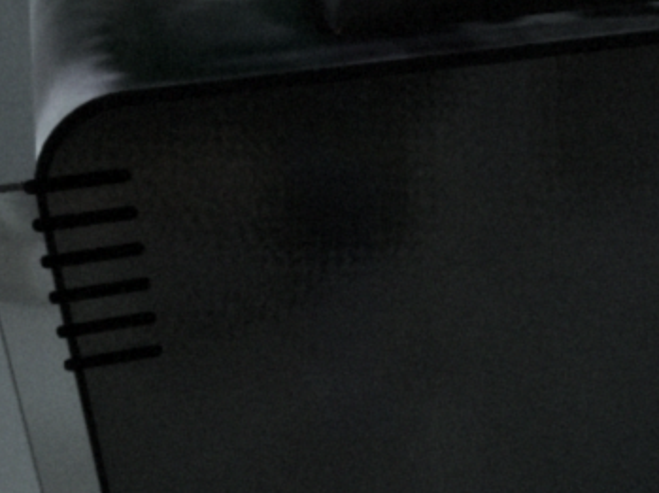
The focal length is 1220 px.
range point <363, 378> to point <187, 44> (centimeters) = 7.6
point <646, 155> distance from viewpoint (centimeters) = 24.9
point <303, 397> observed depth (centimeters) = 25.6
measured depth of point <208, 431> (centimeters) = 25.5
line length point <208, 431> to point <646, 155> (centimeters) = 10.7
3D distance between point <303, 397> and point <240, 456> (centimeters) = 1.9
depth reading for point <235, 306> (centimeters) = 24.4
